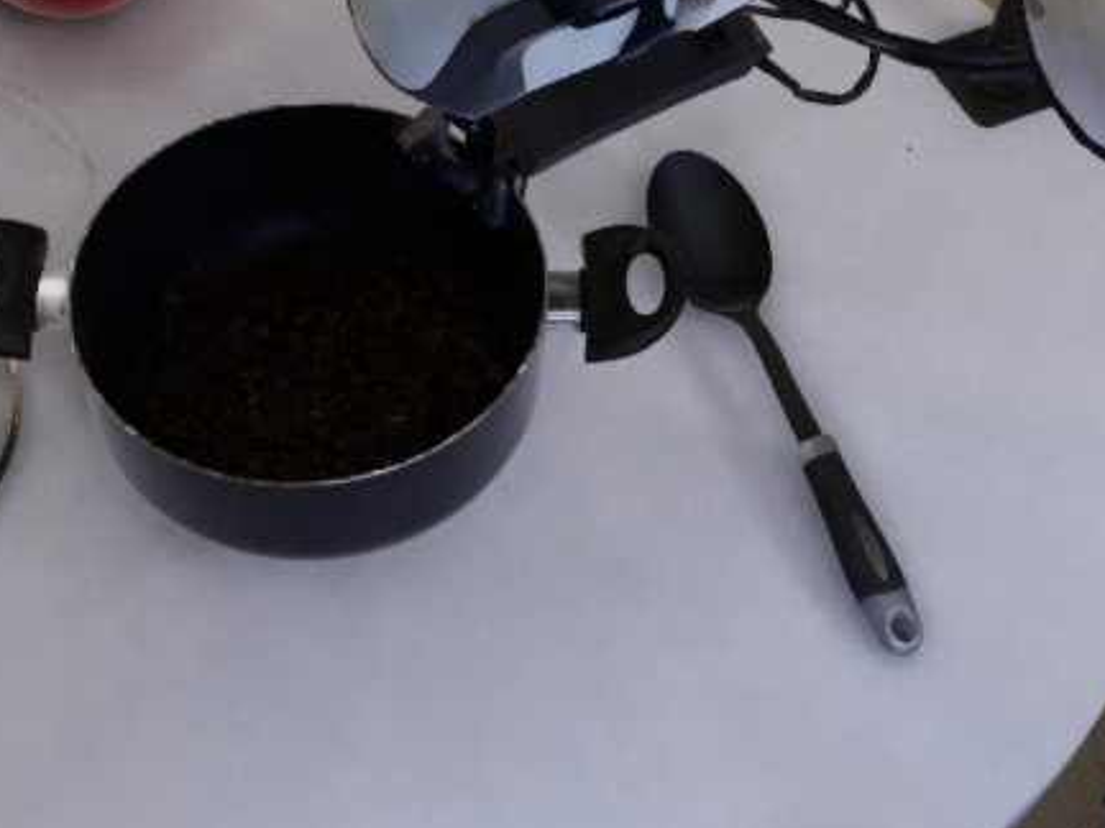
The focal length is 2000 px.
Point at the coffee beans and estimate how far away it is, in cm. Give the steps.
Pixel: (331, 259)
Endpoints: (315, 303), (350, 248)
Apparent span = √((350 - 315)² + (303 - 248)²) = 65 px
Actual span ≈ 3.9 cm
Depth = focal length × actual span / apparent span = 2000 × 3.9 / 65 = 120.0 cm
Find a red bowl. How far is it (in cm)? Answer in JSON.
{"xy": [54, 3], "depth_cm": 126.5}
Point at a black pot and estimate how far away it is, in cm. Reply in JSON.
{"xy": [287, 169], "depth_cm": 112.8}
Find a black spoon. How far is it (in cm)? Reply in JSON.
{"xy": [730, 215], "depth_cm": 122.6}
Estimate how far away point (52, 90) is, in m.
1.268
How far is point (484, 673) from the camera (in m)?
1.042
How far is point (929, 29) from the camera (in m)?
1.374
